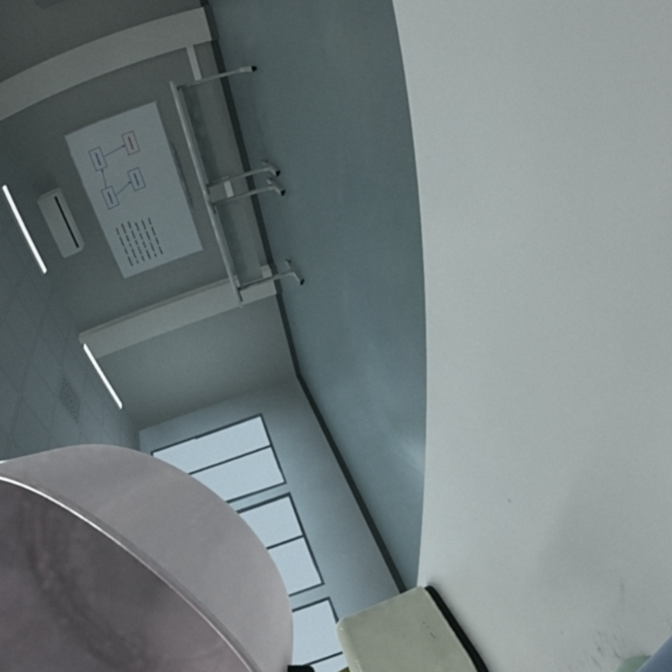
What's the range from the camera to the pink bowl near (x=46, y=568)? (Unit: inches) Reply in plain English.
Roughly 4.6 in from the viewpoint.
2 in — is the spot at pixel (x=124, y=533) closer than that to the camera? Write 1 for yes and 0 for no.
0
How much distance lies between the pink bowl near (x=46, y=568) and the spot at pixel (x=593, y=216), point to point? (Unit: inches) Reply in plain English.
Close to 9.9 in.
Between the spot at pixel (x=486, y=365) and the spot at pixel (x=630, y=624), what's the distance? (Unit: inches) Reply in plain English.
roughly 7.6 in
